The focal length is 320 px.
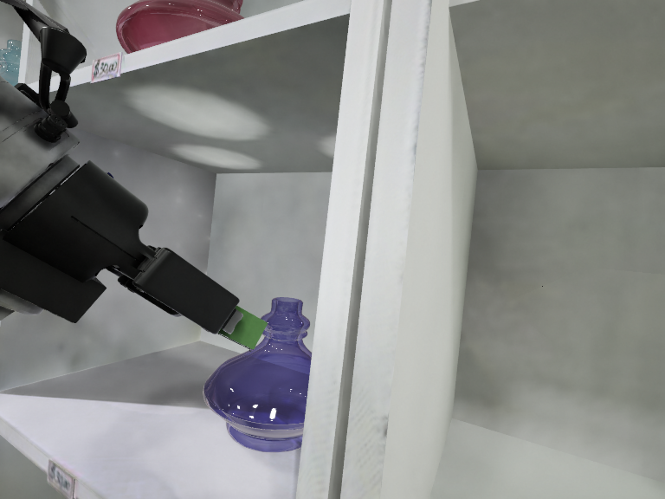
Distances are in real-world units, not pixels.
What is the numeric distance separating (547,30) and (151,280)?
9.35 inches

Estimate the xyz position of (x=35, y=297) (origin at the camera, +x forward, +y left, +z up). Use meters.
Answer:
(0.185, 0.169, -0.027)

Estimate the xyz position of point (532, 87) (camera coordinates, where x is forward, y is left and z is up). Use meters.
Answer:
(0.201, -0.124, 0.100)

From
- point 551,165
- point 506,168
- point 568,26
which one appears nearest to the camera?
point 568,26

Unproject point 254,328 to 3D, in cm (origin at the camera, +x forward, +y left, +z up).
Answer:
(25.4, 6.1, -6.2)

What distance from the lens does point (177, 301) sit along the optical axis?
0.630 ft

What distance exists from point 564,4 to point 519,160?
22.7cm

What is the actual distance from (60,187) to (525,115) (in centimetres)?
30.5

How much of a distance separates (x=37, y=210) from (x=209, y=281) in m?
0.096

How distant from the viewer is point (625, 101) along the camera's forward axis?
0.675 ft

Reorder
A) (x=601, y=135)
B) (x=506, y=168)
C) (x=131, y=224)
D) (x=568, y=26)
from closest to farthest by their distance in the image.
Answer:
(x=568, y=26) < (x=131, y=224) < (x=601, y=135) < (x=506, y=168)

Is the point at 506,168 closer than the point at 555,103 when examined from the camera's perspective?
No

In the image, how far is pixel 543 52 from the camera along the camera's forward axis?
167mm

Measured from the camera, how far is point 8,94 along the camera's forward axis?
17.0 cm

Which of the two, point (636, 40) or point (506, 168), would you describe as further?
point (506, 168)

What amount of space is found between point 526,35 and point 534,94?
64mm

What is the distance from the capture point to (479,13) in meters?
0.146

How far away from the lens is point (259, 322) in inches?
10.11

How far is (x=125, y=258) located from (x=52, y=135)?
7.6 centimetres

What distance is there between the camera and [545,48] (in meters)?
0.164

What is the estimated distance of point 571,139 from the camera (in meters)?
0.271

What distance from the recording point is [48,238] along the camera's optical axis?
18.0 cm

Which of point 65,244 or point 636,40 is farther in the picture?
point 65,244
